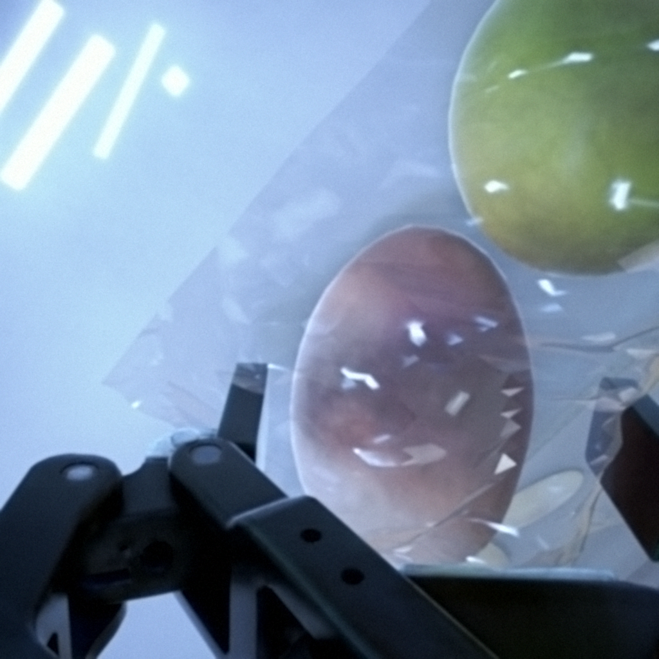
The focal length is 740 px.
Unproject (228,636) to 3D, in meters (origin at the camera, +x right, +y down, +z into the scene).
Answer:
(-0.015, 0.046, 0.111)

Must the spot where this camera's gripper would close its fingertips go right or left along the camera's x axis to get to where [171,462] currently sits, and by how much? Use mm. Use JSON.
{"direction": "left", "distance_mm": 47}

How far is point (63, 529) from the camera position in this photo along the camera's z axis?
98mm

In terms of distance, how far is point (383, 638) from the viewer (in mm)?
77

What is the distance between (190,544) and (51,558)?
27 millimetres

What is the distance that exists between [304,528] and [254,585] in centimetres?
1.0

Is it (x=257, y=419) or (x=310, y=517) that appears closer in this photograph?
(x=310, y=517)

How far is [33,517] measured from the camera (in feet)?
0.327

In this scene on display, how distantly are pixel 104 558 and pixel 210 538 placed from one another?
0.016 m

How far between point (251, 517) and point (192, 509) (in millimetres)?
21

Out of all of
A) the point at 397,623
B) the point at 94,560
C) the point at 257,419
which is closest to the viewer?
the point at 397,623

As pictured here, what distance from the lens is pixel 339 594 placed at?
0.083 meters

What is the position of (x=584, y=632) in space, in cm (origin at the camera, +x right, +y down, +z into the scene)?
(3.0, 3.6, 8.9)

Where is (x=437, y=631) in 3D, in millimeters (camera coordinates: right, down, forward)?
(11, 32, 78)

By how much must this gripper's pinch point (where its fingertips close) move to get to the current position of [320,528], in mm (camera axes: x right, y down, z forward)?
(-23, 10, -79)

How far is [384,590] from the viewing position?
0.084 meters

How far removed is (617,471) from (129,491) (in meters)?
0.097

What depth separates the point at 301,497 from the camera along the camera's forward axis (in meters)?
0.100

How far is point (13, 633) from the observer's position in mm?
80

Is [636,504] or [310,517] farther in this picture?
[636,504]

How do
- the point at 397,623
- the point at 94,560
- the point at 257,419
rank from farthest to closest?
the point at 257,419, the point at 94,560, the point at 397,623

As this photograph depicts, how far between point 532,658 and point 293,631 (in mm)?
33

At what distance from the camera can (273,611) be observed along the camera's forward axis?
98 mm

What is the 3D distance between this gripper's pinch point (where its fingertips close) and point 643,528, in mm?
54

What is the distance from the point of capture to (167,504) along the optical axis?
11.3cm

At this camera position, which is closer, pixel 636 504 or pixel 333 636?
pixel 333 636
